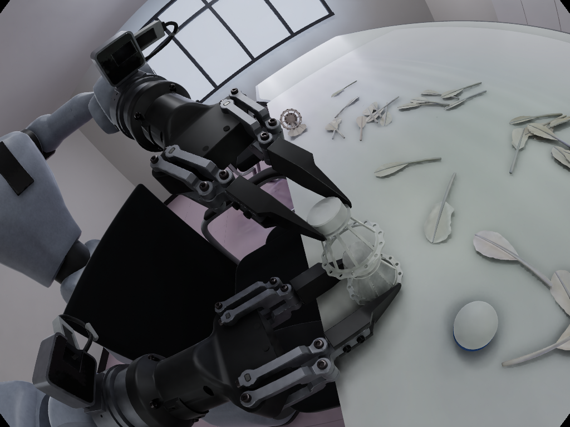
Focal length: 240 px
### camera to the white feather at (439, 213) distance pls
157 millimeters

### Between point (530, 97) and point (439, 38), what's closest to the camera?
point (530, 97)

### whats closer to the camera point (192, 102) or point (148, 393)
point (148, 393)

### depth of point (195, 412)
114 millimeters

### For this image, determine the depth of point (530, 199).
109 millimeters

### Taking 300 millimeters as the threshold, is point (404, 326) beyond it from the camera?
no

